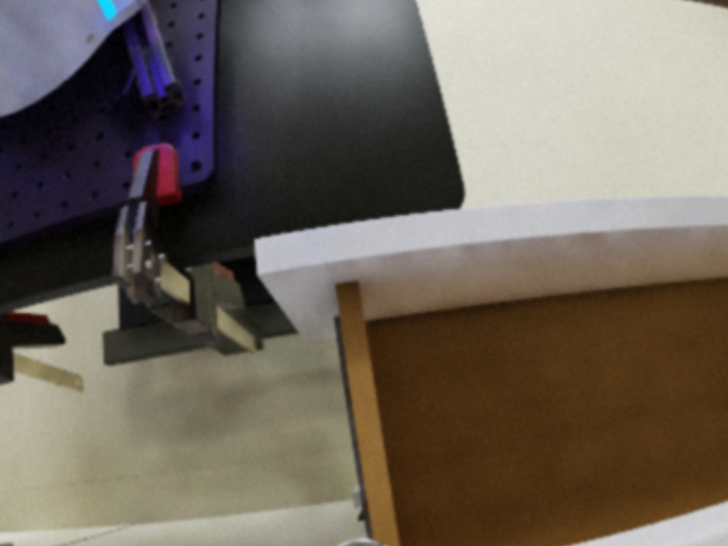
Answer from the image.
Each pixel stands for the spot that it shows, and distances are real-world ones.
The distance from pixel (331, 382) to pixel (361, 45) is seven hundred fifty-one millimetres.
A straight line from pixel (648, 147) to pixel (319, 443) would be one thousand sixty-four millimetres long.
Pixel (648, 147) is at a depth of one thousand one hundred seventy-nine millimetres.
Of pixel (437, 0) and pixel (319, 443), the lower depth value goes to pixel (319, 443).
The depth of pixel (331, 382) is one thousand fifteen millimetres.
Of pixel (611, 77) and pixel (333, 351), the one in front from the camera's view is pixel (333, 351).
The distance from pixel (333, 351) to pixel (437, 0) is one thousand sixteen millimetres.
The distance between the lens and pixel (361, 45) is three hundred seventy-five millimetres.
